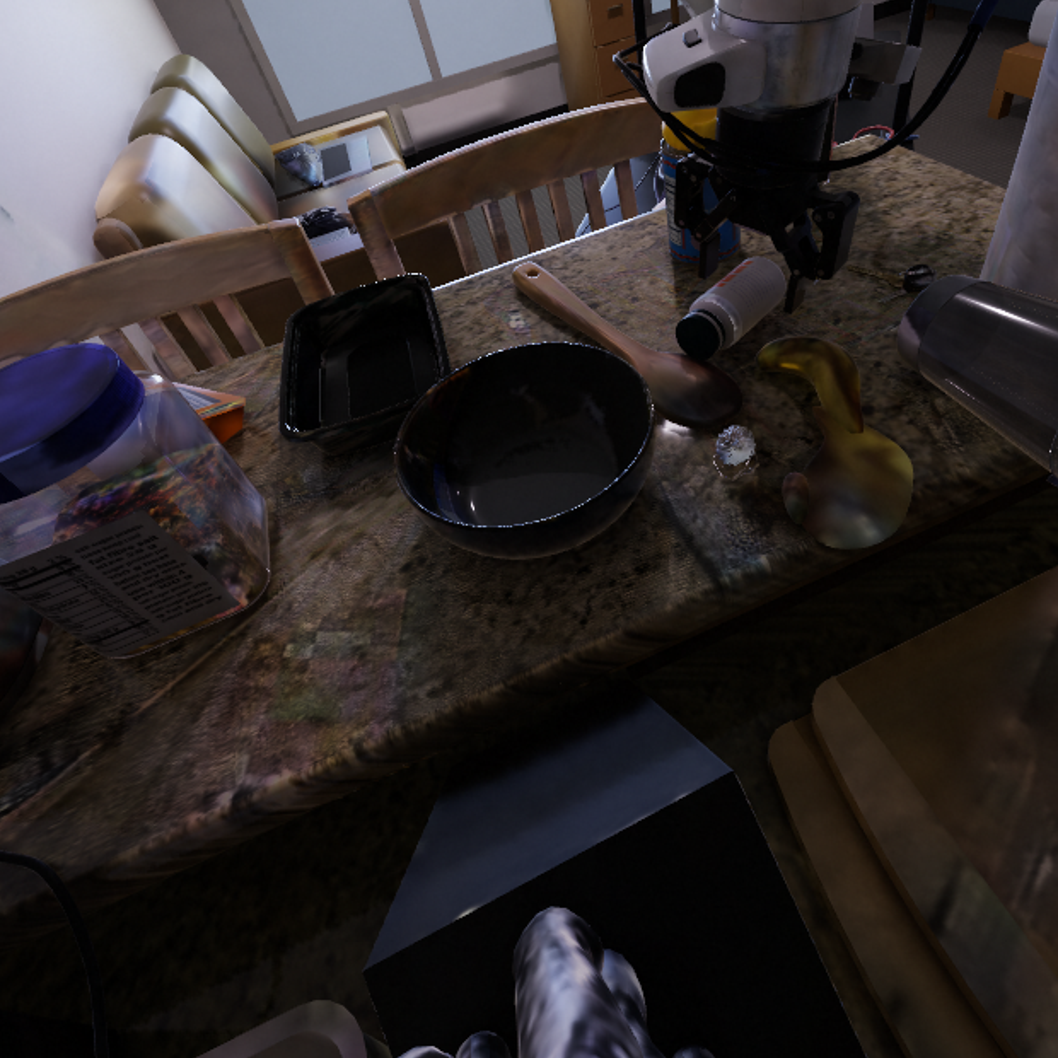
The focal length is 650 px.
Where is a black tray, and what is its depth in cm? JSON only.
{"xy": [330, 372], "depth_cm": 64.0}
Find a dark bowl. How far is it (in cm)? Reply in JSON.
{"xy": [584, 425], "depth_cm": 50.8}
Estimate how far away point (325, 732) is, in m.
0.380
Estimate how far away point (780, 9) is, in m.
0.363
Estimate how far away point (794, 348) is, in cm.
50.4
